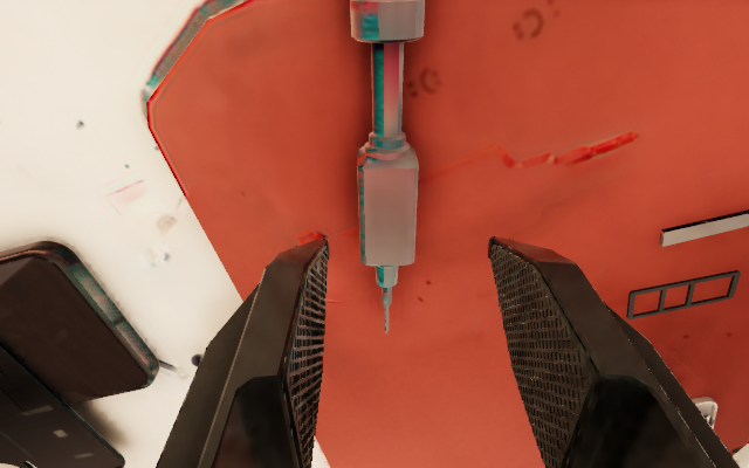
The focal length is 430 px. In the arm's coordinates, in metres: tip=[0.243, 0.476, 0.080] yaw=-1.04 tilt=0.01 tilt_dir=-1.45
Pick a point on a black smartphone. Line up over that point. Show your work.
Black smartphone: pixel (40, 314)
Where the gripper would land: (398, 211)
Error right in the picture ≈ -0.128 m
Error up in the picture ≈ -0.048 m
Picture right, in the arm's axes = (cos(yaw), sin(yaw)) = (cos(-1.04), sin(-1.04)) = (0.506, -0.862)
Picture up, in the arm's axes = (-sin(yaw), cos(yaw)) = (0.862, 0.506)
Move = error right × picture right + error up × picture up = -0.128 × (0.506, -0.862) + (-0.048) × (0.862, 0.506) = (-0.106, 0.086) m
Goal = tip + move = (0.243, 0.476) + (-0.106, 0.086) = (0.137, 0.562) m
Distance to move = √((-0.106)² + 0.086²) = 0.136 m
Lined up before the move (within 0.02 m)? 0.136 ≥ 0.02, so no
